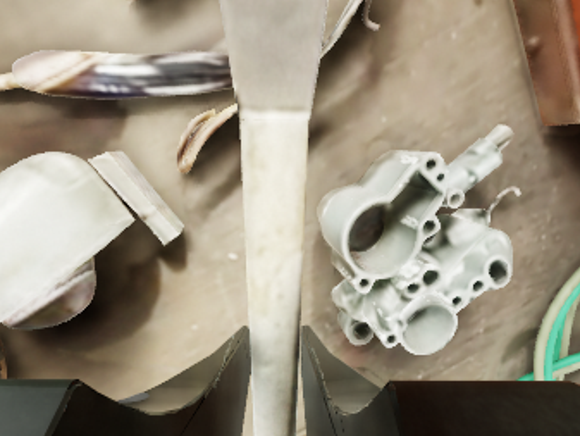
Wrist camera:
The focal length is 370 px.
- Which sits in front relative to the camera, the grey rounded cover near (19, 242) or the surface at (448, 283)? Reply in plain English.
- Pretty sure it's the grey rounded cover near (19, 242).
- How far does the camera sit from the surface at (14, 2) (cm)? Reply in plain English.
- Its depth is about 18.0 cm.
- As seen in the photo, which lies farther from the camera: the surface at (203, 386) or the surface at (446, 99)? Reply in plain English.
- It's the surface at (446, 99).
- How far is the surface at (7, 290) from the grey rounded cover near (19, 242) (cm)? Reply in plain English.
- Roughly 1.9 cm.
- Find the distance between the surface at (7, 290) and the camera. Give it in cm. Reply in plain English.
- Approximately 13.5 cm.
- Estimate depth: the surface at (9, 159). Give it in cm. Reply in plain English.
- Close to 18.8 cm.
- Estimate the distance between the camera and the surface at (350, 85). Give it in cm. Reply in plain English.
- I'd say 20.9 cm.
